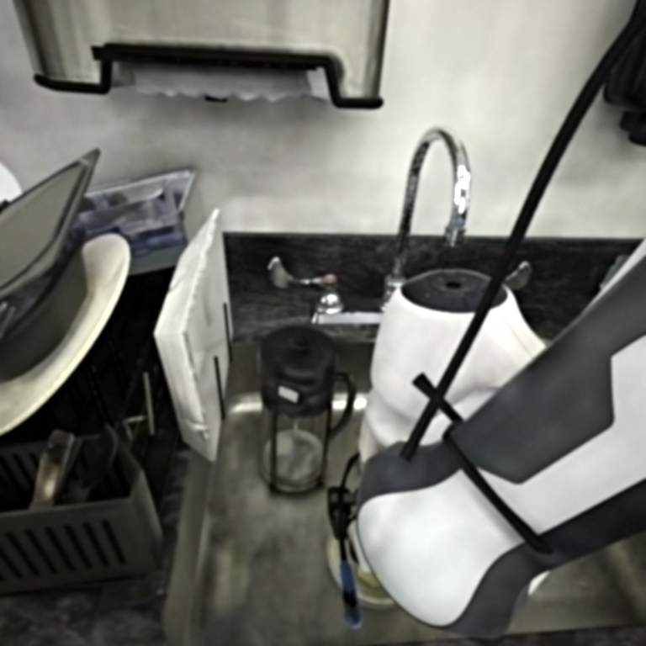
- camera range to the french press at pixel (294, 435): 535 mm
- depth to the tap lever at pixel (276, 267): 625 mm
- the french press at pixel (294, 435) → point (585, 595) length: 389 mm
- further back: point (209, 113) or point (235, 632): point (209, 113)
- sensor-to-point (323, 639) distance: 470 mm
- point (299, 194) observed depth: 676 mm
